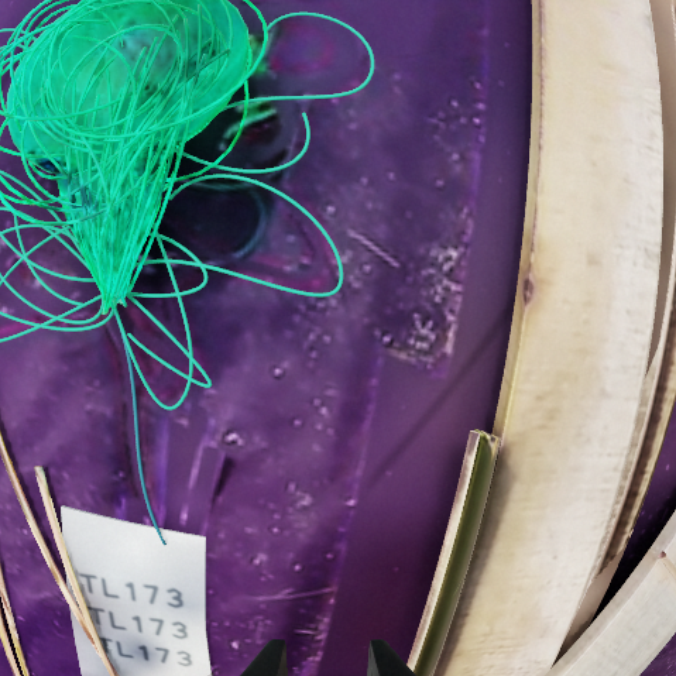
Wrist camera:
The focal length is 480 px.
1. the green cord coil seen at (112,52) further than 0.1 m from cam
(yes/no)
yes
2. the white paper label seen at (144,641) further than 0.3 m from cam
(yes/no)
no
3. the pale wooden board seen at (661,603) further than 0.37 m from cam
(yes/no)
no
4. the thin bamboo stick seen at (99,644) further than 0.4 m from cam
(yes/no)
no
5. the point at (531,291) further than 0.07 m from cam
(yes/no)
yes
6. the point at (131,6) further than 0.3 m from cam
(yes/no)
no
